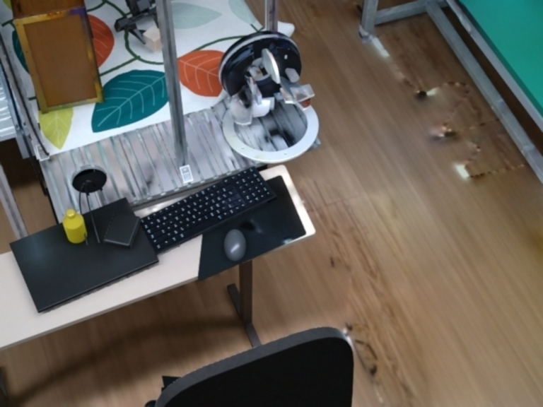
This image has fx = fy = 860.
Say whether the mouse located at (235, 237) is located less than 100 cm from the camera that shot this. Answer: No.
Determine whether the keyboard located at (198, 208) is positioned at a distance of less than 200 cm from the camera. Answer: No.
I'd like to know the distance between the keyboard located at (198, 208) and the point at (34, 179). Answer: 121 cm.
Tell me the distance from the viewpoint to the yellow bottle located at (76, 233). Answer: 228 cm.
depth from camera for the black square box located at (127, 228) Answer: 232 cm.
